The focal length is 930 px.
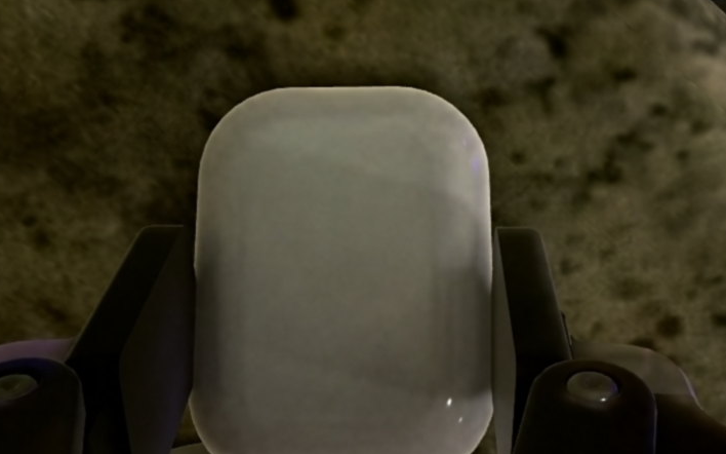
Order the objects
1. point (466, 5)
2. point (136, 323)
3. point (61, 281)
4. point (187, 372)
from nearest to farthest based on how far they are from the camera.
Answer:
1. point (136, 323)
2. point (187, 372)
3. point (466, 5)
4. point (61, 281)

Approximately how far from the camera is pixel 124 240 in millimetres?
173

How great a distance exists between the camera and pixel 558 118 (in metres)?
0.163

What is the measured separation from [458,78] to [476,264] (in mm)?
41

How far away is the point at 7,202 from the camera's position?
17.0cm

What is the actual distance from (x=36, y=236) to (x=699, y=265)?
123 millimetres

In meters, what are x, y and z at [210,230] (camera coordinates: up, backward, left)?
(0.000, -0.136, 0.022)

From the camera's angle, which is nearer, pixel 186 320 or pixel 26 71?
pixel 186 320

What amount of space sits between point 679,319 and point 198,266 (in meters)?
0.097

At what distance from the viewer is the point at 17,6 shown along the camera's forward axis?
15.5cm

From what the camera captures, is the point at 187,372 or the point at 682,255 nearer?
the point at 187,372

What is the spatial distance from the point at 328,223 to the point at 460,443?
0.036m

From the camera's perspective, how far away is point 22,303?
179 millimetres

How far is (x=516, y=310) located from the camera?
4.17 inches

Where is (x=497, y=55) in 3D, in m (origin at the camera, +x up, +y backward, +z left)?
(0.029, -0.158, -0.023)

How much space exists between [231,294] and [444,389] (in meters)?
0.032

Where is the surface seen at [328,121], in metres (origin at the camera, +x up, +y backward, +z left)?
(0.015, -0.136, 0.005)

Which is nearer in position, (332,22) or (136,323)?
(136,323)

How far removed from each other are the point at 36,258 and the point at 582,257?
0.101m

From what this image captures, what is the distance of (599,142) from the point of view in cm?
16.4

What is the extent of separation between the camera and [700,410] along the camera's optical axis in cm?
9.3

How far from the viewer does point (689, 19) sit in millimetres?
157

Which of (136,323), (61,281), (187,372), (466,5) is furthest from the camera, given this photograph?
(61,281)
